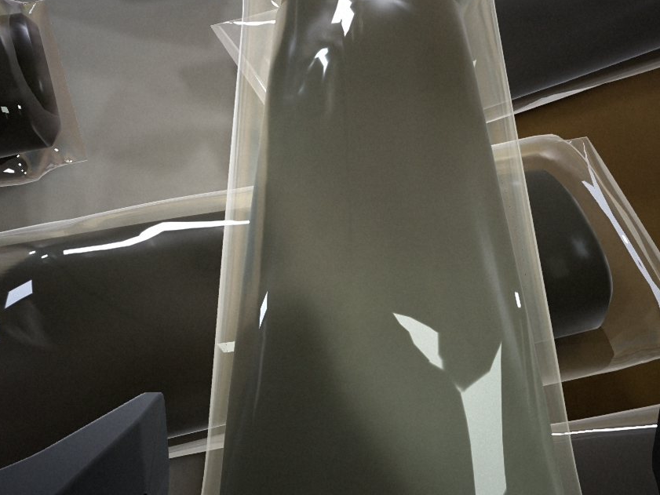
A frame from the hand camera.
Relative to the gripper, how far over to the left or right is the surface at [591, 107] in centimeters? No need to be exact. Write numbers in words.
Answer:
right by six centimetres
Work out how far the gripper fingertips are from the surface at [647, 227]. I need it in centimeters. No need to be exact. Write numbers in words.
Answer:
eleven centimetres
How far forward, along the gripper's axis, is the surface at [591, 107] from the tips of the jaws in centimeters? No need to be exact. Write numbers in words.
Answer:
thirteen centimetres
